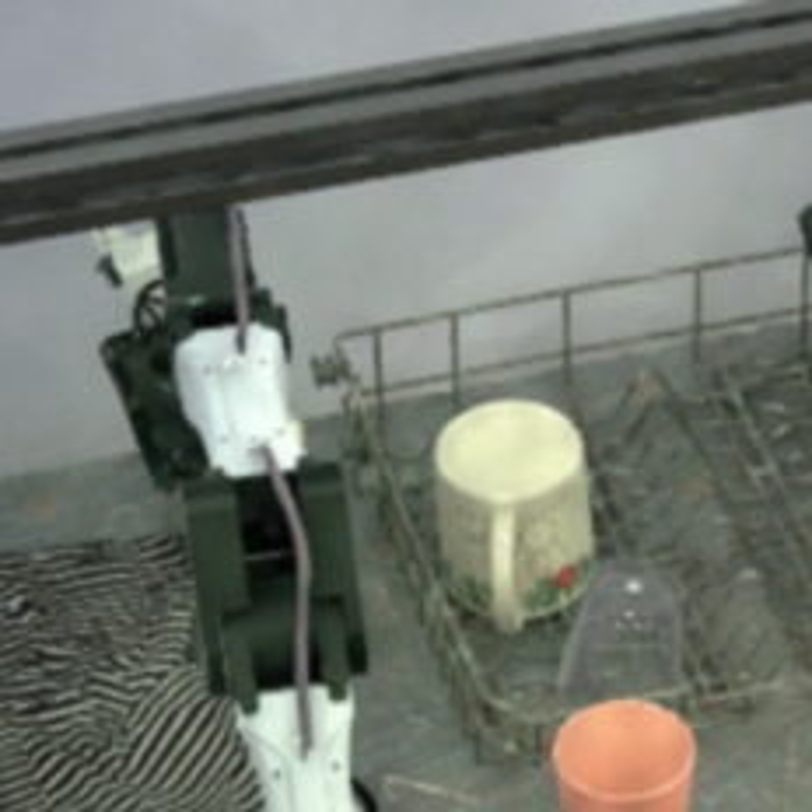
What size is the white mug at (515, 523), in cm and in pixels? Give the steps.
Real size ≈ 15.0 cm
Edge pixels: (505, 402), (523, 619)
Size in pixels = √((523 - 505)² + (619 - 402)²) = 218 px
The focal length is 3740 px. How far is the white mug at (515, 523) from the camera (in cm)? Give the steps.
Distance from the camera = focal length × real size / size in pixels = 3740 × 15.0 / 218 = 257.3 cm
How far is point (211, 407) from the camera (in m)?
2.193
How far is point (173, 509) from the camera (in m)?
2.685
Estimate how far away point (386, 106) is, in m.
1.353
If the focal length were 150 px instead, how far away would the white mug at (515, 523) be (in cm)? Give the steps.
Distance from the camera = focal length × real size / size in pixels = 150 × 15.0 / 218 = 10.3 cm
